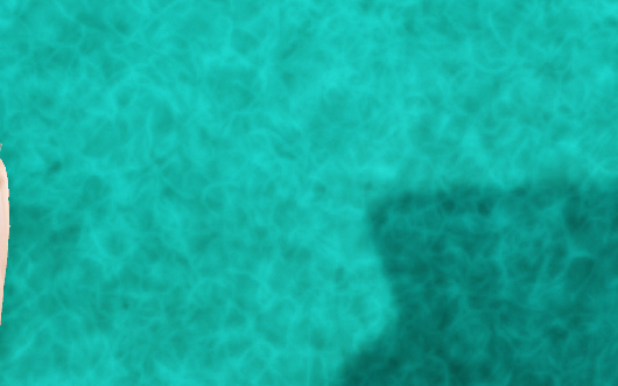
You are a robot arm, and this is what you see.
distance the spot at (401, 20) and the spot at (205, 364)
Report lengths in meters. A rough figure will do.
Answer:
approximately 0.03 meters
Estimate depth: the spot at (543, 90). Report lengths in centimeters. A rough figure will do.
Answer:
approximately 9 centimeters
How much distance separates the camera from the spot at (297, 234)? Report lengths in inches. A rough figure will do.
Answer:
approximately 4 inches
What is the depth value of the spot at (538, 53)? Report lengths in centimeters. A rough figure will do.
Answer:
approximately 10 centimeters
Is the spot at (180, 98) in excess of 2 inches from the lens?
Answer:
yep
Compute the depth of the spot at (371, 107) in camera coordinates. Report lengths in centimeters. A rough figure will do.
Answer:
approximately 10 centimeters
